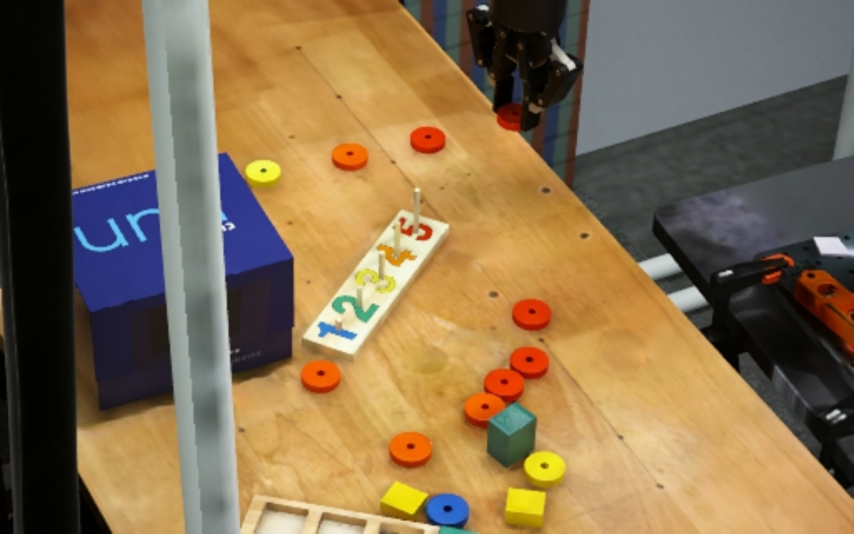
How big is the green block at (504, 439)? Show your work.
True size ≈ 5.6 cm
Opposite edges: (487, 451), (537, 417)
Size in pixels = √((537 − 487)² + (451 − 417)²) = 60 px
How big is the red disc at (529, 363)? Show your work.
True size ≈ 3.7 cm
Opposite edges: (509, 363), (548, 363)
Size in pixels = 548 − 509 = 39 px
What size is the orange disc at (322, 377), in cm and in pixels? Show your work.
True size ≈ 3.6 cm
Opposite edges: (300, 377), (339, 377)
Size in pixels = 339 − 300 = 39 px
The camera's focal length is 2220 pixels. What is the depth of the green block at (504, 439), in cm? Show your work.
Distance from the camera = focal length × true size / size in pixels = 2220 × 5.6 / 60 = 207.2 cm
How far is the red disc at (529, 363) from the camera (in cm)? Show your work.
Distance from the camera = focal length × true size / size in pixels = 2220 × 3.7 / 39 = 210.6 cm
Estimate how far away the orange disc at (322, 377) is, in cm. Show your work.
Distance from the camera = focal length × true size / size in pixels = 2220 × 3.6 / 39 = 204.9 cm
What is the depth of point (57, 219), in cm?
151.1
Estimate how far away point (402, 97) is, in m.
2.380
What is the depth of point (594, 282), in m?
2.154
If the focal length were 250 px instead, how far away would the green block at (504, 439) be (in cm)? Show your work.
Distance from the camera = focal length × true size / size in pixels = 250 × 5.6 / 60 = 23.3 cm
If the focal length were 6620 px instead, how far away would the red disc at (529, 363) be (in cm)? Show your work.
Distance from the camera = focal length × true size / size in pixels = 6620 × 3.7 / 39 = 628.1 cm
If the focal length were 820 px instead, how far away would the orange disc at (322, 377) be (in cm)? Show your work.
Distance from the camera = focal length × true size / size in pixels = 820 × 3.6 / 39 = 75.7 cm
